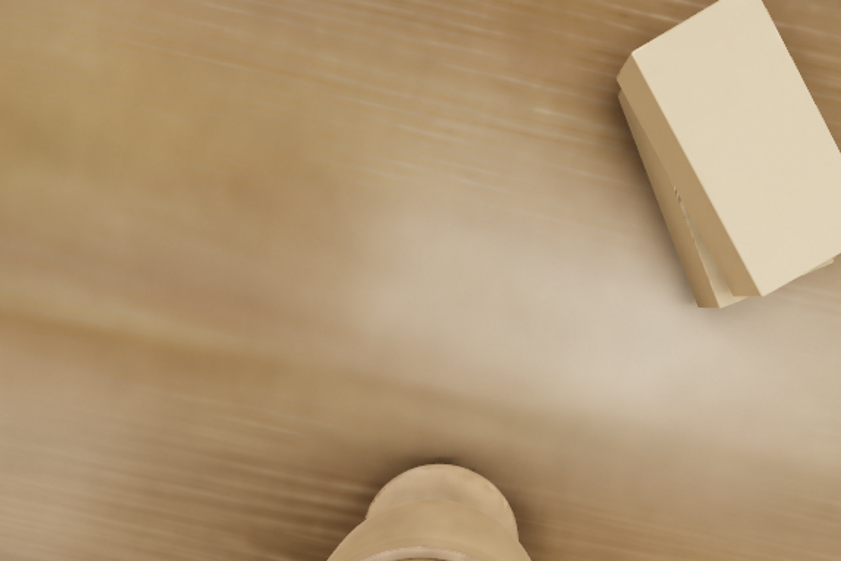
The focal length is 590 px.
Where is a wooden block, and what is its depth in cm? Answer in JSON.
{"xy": [740, 123], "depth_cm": 12.8}
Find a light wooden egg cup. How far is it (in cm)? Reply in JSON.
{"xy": [435, 504], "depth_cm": 11.9}
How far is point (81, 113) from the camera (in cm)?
15.7
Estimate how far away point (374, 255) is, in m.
0.160
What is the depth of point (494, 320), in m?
0.161
